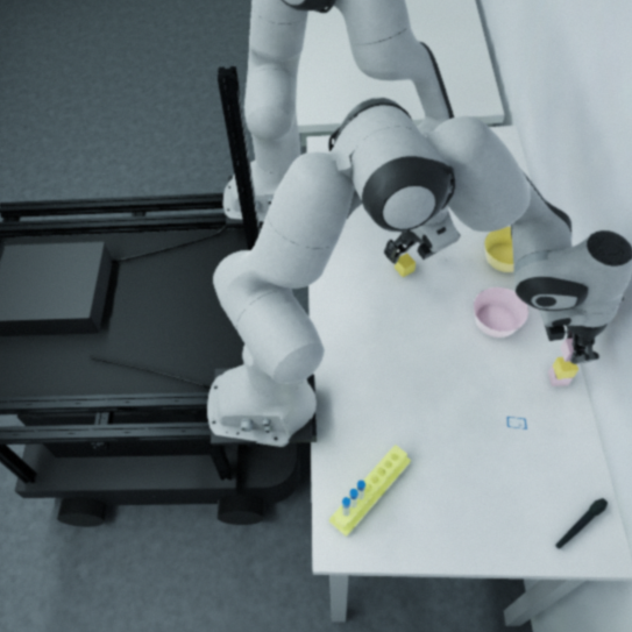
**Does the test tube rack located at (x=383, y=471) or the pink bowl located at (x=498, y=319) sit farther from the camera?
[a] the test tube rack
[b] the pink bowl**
[b]

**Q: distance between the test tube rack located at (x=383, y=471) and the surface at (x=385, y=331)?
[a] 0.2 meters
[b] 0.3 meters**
[b]

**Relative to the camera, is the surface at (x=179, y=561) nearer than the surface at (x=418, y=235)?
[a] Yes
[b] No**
[b]

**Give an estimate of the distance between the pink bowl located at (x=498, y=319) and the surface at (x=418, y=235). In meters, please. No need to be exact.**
0.3 meters

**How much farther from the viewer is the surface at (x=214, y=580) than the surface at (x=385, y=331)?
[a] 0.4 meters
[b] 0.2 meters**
[a]

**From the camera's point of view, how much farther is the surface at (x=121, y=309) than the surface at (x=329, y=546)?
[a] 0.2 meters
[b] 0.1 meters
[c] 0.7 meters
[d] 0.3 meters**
[d]

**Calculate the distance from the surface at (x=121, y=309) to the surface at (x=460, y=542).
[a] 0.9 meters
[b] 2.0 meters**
[a]

